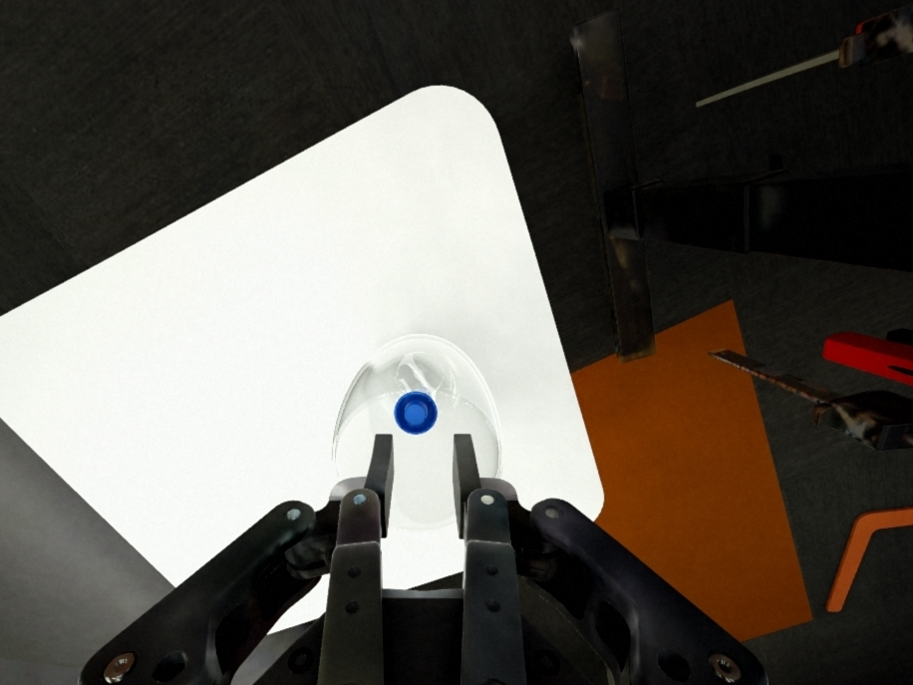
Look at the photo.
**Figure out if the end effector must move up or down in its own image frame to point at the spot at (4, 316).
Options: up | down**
up

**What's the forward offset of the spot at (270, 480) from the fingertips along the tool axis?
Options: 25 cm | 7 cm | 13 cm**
13 cm

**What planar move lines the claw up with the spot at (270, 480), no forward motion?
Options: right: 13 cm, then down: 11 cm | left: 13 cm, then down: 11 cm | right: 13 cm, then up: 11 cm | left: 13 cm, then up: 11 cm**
left: 13 cm, then down: 11 cm

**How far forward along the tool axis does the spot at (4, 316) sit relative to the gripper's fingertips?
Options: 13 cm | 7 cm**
13 cm

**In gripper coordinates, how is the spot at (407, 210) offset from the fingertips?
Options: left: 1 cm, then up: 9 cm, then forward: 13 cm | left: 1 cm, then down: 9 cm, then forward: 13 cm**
left: 1 cm, then up: 9 cm, then forward: 13 cm

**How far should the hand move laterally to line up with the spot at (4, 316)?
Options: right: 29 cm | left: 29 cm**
left: 29 cm

